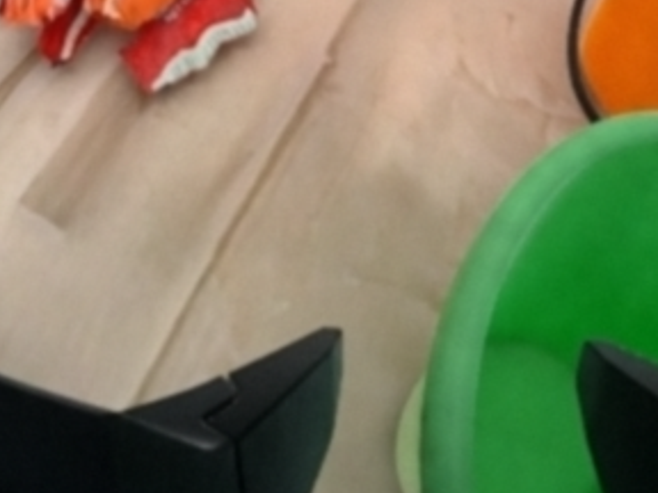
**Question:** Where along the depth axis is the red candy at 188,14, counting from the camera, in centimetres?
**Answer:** About 25.3 cm from the camera.

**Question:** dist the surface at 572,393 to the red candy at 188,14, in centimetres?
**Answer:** Just about 26.7 cm.

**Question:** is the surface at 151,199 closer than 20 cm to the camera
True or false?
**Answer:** False

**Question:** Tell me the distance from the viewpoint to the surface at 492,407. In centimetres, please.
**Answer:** It's 22.9 cm away.

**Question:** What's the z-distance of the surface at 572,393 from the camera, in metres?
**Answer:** Approximately 0.235 m.

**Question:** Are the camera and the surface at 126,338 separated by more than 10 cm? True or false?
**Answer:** True

